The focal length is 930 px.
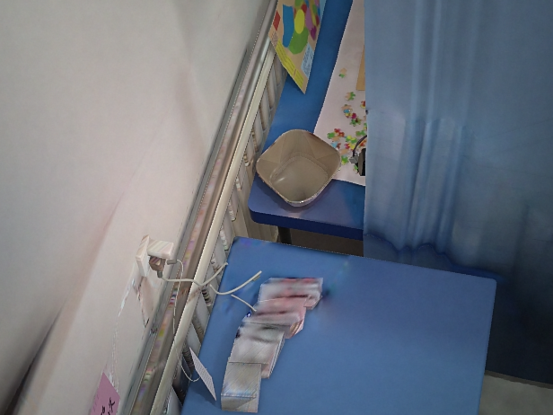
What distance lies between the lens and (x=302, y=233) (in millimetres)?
3296

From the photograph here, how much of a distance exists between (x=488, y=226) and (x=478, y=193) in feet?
0.46

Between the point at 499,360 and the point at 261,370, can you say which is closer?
the point at 261,370

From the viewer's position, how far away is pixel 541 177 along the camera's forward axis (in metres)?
1.99

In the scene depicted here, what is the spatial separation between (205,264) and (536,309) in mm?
907

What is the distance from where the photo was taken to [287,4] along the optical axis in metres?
2.64

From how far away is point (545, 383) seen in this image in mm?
2877

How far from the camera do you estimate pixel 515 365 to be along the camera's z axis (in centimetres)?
282.1

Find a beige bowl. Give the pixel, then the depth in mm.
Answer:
[293, 176], 2557 mm

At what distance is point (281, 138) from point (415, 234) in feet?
1.52

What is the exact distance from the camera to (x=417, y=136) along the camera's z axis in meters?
2.01

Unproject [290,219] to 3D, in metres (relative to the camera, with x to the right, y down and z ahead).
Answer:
(0.038, 0.033, 2.503)

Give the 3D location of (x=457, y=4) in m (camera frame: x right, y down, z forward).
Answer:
(0.325, -0.363, 1.677)

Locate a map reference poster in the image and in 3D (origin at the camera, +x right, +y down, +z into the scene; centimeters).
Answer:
[296,39], at (5.8, -48.4, 268.2)

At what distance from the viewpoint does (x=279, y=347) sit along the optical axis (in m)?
2.27

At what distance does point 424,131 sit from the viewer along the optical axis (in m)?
1.99

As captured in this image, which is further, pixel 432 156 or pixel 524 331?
pixel 524 331

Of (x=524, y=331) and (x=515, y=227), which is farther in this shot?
(x=524, y=331)

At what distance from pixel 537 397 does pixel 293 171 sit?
3.582 feet

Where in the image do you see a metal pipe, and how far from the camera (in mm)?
(262, 42), 2515 mm
